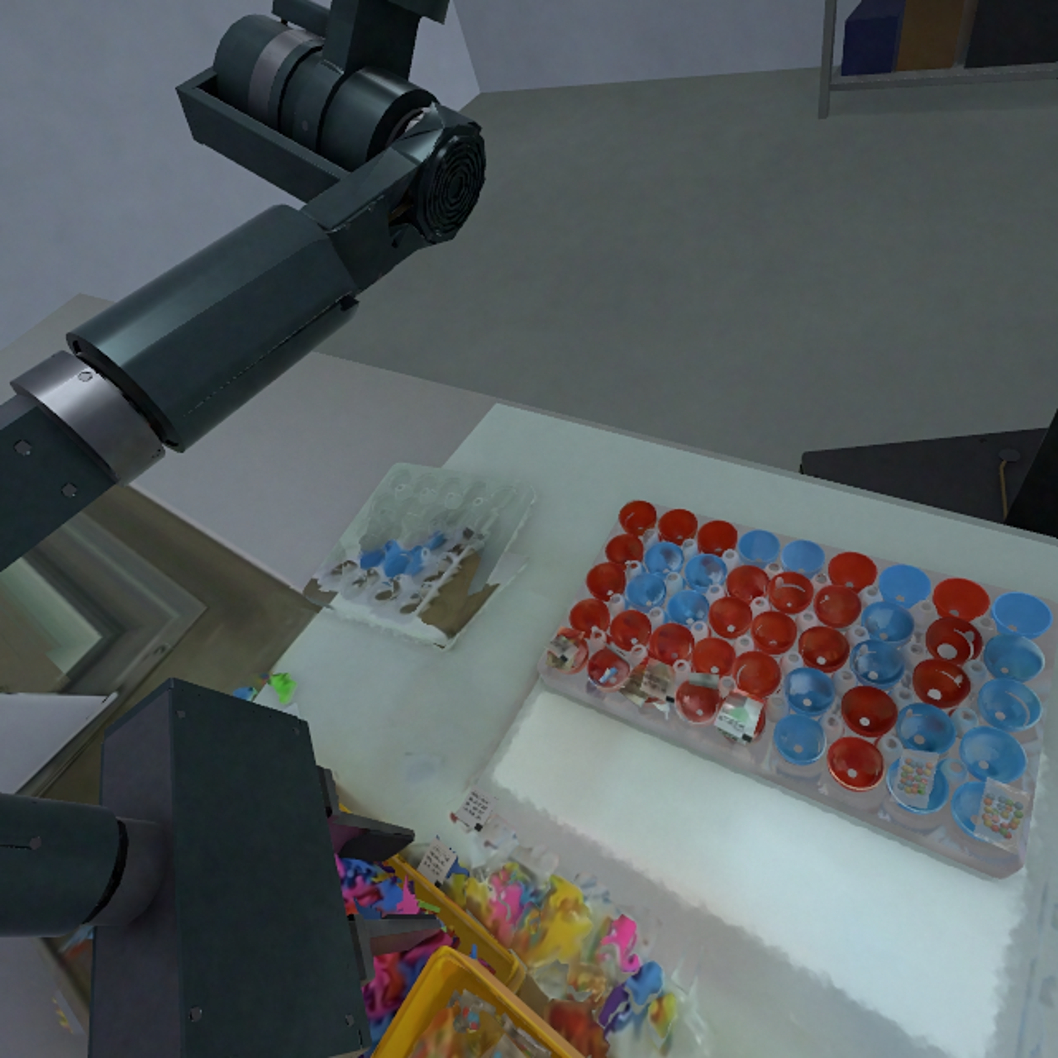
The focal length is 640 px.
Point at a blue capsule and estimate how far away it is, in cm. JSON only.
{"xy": [797, 731], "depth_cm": 39.8}
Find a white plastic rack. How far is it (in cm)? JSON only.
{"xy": [399, 561], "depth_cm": 58.9}
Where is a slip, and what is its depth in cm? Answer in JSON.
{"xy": [736, 718], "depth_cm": 38.9}
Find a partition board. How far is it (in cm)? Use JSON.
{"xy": [35, 764], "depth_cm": 56.9}
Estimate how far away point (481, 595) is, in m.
0.546
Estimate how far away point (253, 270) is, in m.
0.238
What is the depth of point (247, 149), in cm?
31.1
